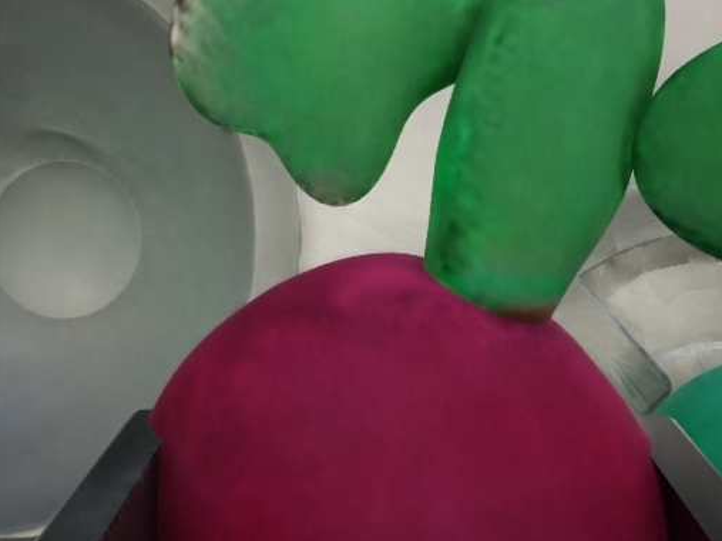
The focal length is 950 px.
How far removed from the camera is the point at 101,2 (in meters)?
0.245

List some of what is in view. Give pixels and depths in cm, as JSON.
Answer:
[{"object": "pink beet plush", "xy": [295, 477], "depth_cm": 8.8}]

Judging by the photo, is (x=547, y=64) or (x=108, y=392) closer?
(x=547, y=64)

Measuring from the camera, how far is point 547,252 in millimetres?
96

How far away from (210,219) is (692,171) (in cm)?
19.3

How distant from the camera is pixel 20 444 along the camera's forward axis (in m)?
0.268

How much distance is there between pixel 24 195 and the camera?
0.954ft

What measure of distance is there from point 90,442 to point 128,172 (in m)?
0.080

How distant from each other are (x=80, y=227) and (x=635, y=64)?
22.5 centimetres

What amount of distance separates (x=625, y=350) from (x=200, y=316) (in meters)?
0.126

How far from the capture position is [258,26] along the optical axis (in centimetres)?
10.2

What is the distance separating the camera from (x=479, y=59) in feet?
0.318

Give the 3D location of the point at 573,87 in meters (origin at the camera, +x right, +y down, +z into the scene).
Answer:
(0.021, -0.018, 0.093)

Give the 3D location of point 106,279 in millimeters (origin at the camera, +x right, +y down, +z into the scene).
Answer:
(-77, 3, 289)

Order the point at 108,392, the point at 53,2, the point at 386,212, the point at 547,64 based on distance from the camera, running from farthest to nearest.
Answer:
the point at 108,392 → the point at 53,2 → the point at 386,212 → the point at 547,64

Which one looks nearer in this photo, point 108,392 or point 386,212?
point 386,212

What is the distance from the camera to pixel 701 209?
0.095 meters

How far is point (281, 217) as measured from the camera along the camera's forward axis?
221 millimetres
